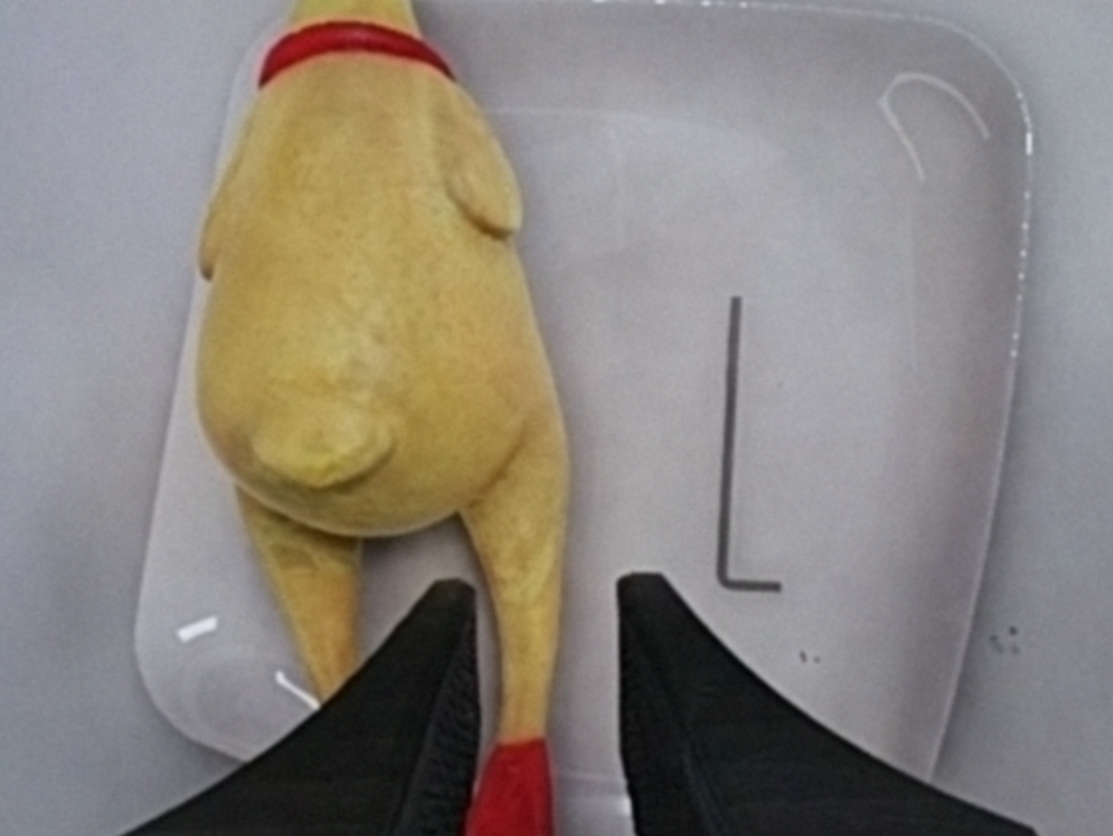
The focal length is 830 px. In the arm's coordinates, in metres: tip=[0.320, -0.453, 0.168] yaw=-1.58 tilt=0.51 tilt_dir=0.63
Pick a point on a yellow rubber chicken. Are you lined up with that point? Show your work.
Yellow rubber chicken: pixel (326, 351)
Going straight down, the gripper lands at: (681, 556)
Gap right in the image ~ -0.059 m
Gap up in the image ~ 0.049 m
Image right, in the arm's axes = (cos(yaw), sin(yaw)) = (cos(-1.58), sin(-1.58)) = (-0.009, -1.000)
Image up, in the arm's axes = (-sin(yaw), cos(yaw)) = (1.000, -0.009)
Move = gap right * image right + gap up * image up = -0.059 * (-0.009, -1.000) + 0.049 * (1.000, -0.009) = (0.050, 0.059) m
New position = tip + move = (0.320, -0.453) + (0.050, 0.059) = (0.370, -0.394) m
Distance to move = sqrt(0.050**2 + 0.059**2) = 0.077 m
Lined up (within 0.02 m)? 0.077 >= 0.02, so no
